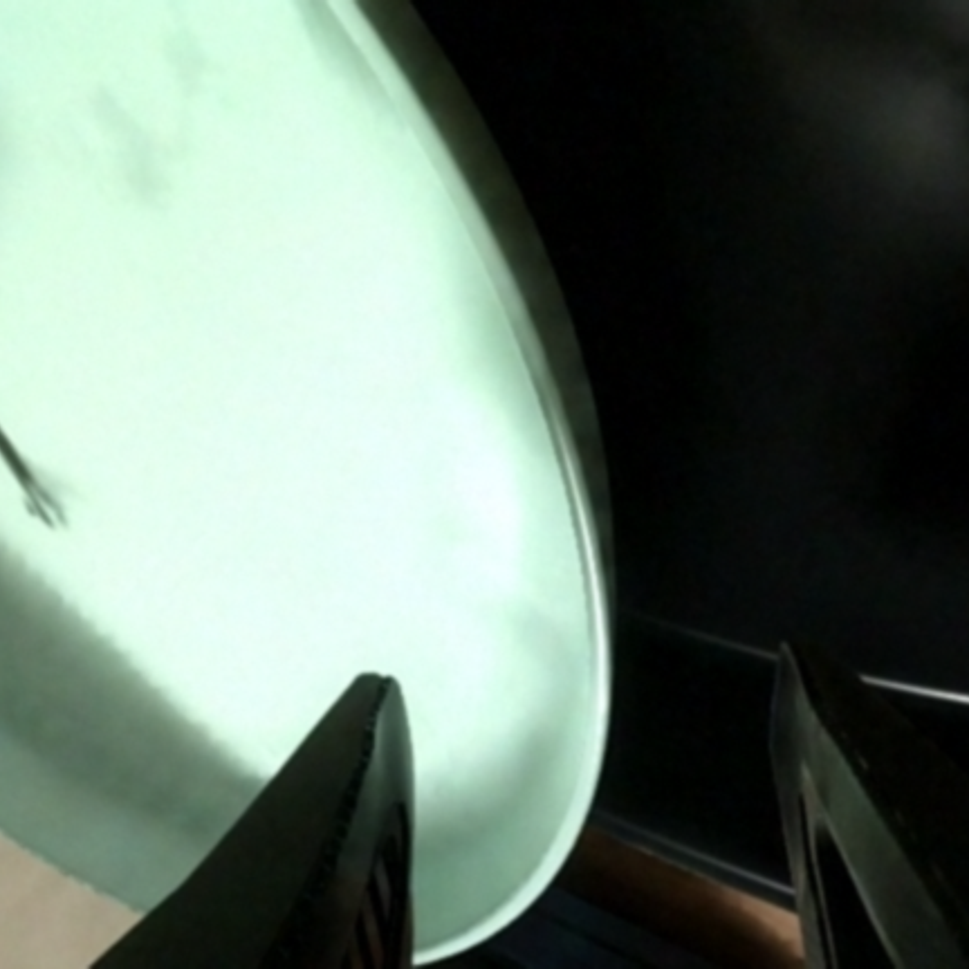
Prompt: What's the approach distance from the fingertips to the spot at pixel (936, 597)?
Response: 0.5 in

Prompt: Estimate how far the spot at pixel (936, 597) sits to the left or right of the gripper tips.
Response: 1.4 in to the right

